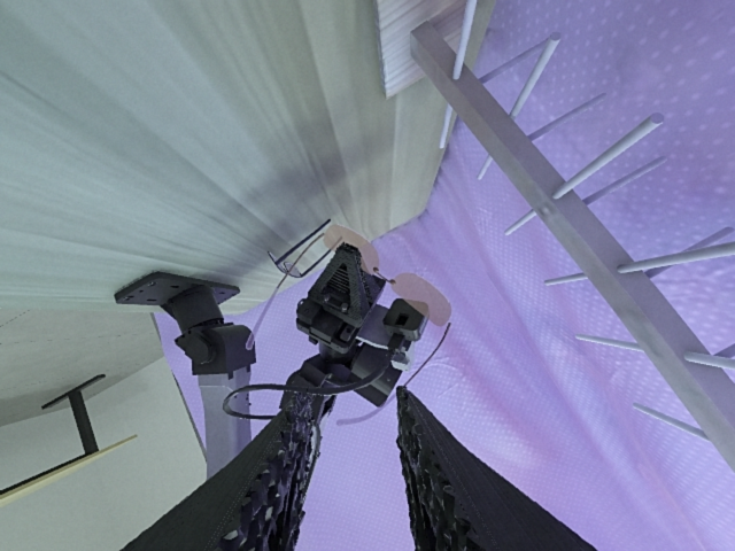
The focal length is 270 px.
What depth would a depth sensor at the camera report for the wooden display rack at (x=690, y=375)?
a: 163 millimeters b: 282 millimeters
a

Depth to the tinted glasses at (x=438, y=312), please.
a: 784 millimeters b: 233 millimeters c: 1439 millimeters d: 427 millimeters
b

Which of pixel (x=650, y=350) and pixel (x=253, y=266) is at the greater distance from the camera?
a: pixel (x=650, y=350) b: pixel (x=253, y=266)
b

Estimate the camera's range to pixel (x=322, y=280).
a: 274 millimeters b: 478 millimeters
a

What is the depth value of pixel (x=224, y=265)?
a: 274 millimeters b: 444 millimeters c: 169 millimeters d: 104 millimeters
b

